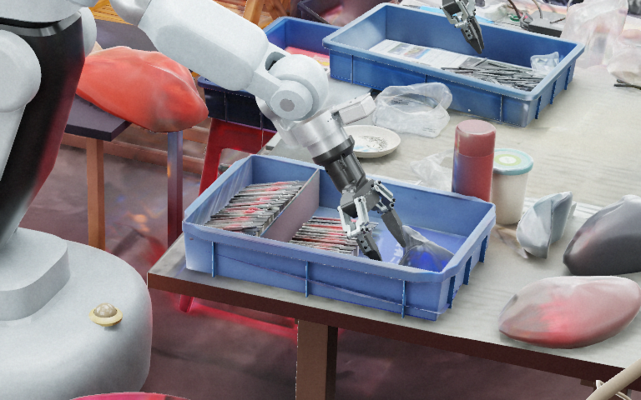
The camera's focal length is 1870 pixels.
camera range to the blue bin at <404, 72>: 346 centimeters
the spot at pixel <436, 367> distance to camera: 385 centimeters
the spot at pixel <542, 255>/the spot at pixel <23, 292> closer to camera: the spot at pixel <542, 255>
